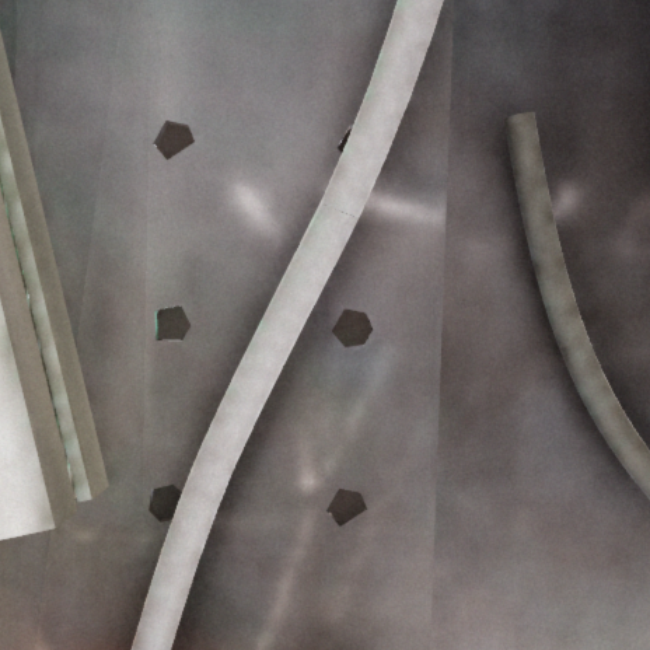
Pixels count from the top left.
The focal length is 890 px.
Give me the range from the camera to the spot at pixel [647, 243].
(1) 13.8 centimetres
(2) 8.8 centimetres

1

What is the distance between the camera and the spot at pixel [339, 216]?
(1) 10.3 centimetres
(2) 5.4 centimetres

1

What is the depth value of the spot at pixel [489, 380]?
(1) 13.8 centimetres
(2) 6.7 centimetres

1

How far away from the viewer does the spot at pixel [223, 635] sit?
(1) 1.3 centimetres
(2) 5.9 centimetres
(3) 2.8 centimetres
(4) 12.5 centimetres

4

how far is it the spot at pixel [647, 243] to the spot at pixel [143, 226]
(1) 11.6 centimetres
(2) 7.6 centimetres

2

